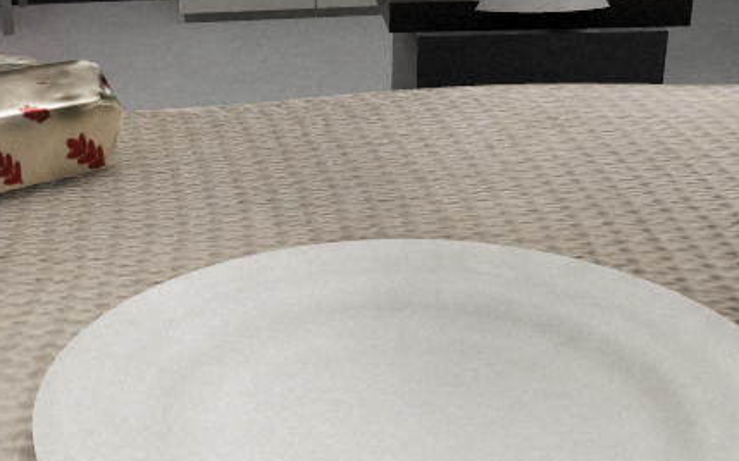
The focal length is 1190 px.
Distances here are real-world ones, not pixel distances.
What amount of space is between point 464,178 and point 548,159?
0.125ft

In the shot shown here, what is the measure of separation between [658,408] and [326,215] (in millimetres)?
157

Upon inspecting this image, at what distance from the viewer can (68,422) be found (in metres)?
0.26

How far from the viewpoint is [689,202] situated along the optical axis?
1.417 ft

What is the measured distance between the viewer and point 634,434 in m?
0.29

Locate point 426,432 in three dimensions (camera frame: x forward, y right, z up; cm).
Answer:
(28.6, 1.3, -4.8)

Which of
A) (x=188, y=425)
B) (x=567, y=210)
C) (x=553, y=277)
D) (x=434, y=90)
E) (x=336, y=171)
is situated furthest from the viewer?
(x=434, y=90)

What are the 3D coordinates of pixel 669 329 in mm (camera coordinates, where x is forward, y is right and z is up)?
(320, 78, -26)

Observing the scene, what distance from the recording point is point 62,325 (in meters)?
0.34

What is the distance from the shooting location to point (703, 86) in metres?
0.56

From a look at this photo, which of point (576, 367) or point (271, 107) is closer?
point (576, 367)

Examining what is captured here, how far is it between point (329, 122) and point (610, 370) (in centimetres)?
22.1

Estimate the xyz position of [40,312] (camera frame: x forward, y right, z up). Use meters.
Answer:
(0.347, -0.098, -0.024)

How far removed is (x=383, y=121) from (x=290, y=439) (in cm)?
24.4

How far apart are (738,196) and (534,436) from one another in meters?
0.19

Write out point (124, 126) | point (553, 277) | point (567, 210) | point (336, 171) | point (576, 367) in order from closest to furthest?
point (576, 367) → point (553, 277) → point (567, 210) → point (336, 171) → point (124, 126)

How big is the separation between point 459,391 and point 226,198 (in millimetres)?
159

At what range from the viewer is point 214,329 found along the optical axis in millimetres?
325

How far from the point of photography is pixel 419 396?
0.30 m

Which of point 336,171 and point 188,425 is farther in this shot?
point 336,171

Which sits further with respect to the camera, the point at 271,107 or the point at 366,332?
the point at 271,107

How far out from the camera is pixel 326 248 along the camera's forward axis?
0.36 meters

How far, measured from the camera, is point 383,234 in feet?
1.33
